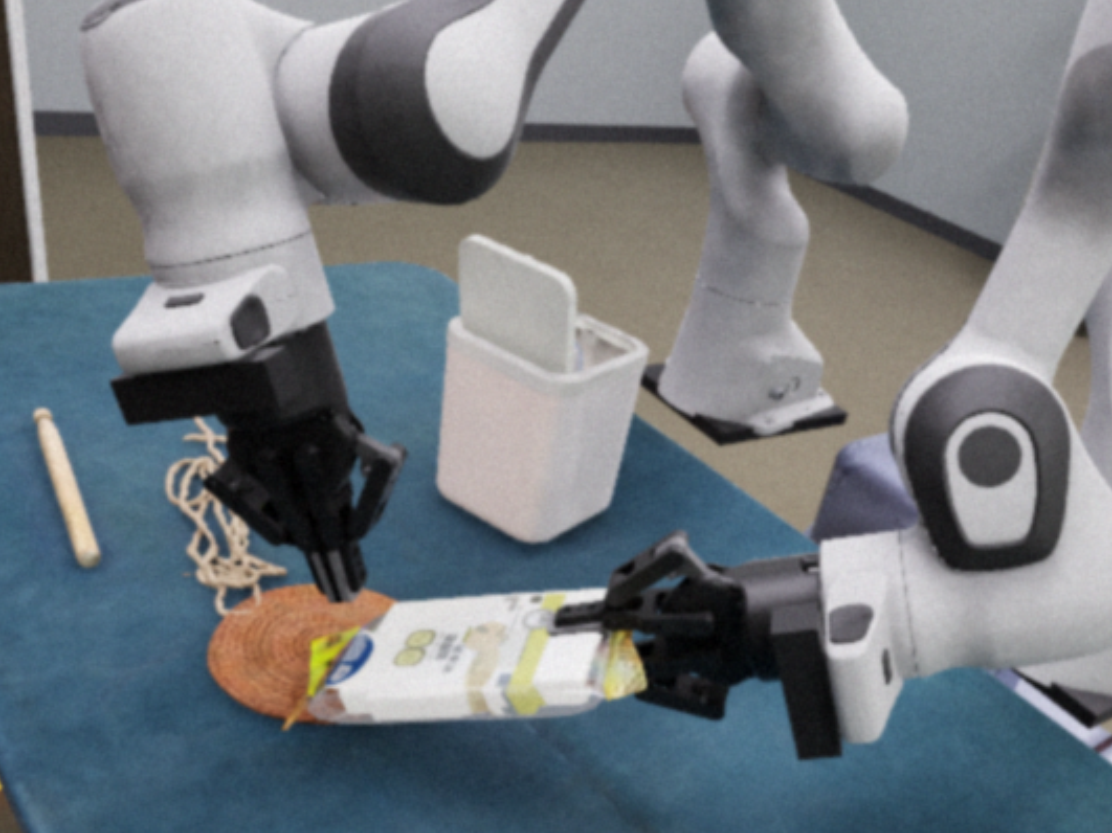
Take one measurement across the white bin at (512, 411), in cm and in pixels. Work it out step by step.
Actual size: about 16.7 cm
Opposite edges: (446, 373), (630, 421)
Apparent size = sqrt((630 - 446)^2 + (421 - 373)^2) = 190 px
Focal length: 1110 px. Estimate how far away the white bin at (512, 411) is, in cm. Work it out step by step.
Depth = focal length * actual size / apparent size = 1110 * 16.7 / 190 = 97.6 cm
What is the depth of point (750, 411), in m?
1.252
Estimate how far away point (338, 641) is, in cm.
76.0
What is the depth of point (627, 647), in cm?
67.7
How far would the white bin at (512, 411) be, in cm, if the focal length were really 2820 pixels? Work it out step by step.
Depth = focal length * actual size / apparent size = 2820 * 16.7 / 190 = 247.9 cm
